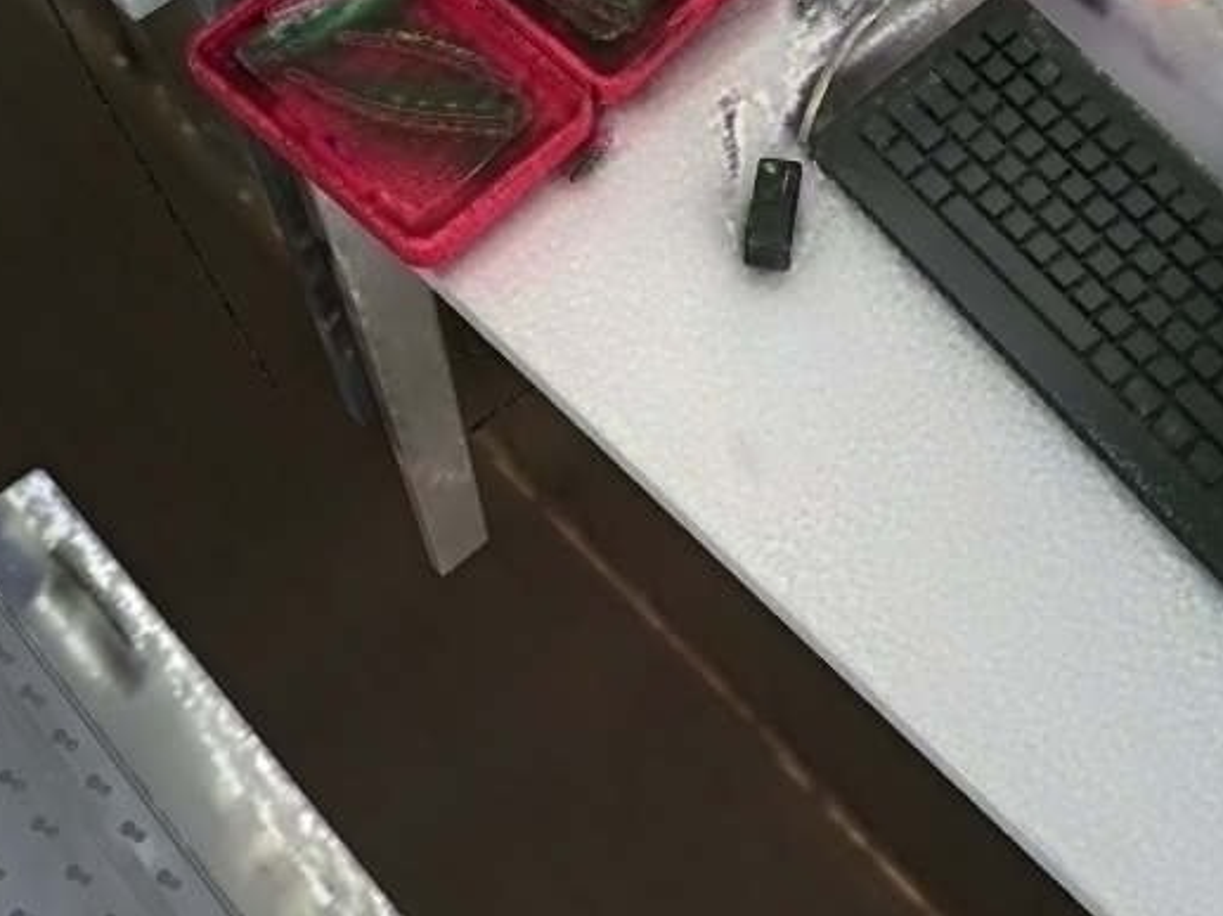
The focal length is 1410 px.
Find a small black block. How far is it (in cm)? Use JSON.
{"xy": [772, 218], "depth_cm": 72.3}
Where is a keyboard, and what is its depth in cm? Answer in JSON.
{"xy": [1034, 178], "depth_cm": 74.1}
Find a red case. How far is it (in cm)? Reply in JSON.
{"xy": [441, 46], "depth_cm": 78.3}
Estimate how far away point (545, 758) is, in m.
1.338
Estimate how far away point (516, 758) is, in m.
1.338
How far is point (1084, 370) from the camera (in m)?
0.700
